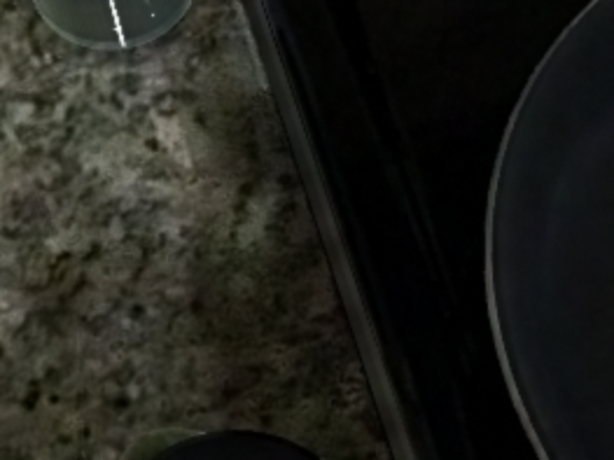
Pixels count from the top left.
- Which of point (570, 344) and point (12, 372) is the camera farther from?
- point (12, 372)
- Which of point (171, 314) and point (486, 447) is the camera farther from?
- point (171, 314)
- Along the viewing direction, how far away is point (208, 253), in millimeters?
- 489 millimetres
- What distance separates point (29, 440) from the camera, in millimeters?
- 459 millimetres
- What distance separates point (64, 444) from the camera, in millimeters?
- 458 millimetres
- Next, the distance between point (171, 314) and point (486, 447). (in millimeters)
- 144 millimetres
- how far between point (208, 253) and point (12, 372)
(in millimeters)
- 90 millimetres
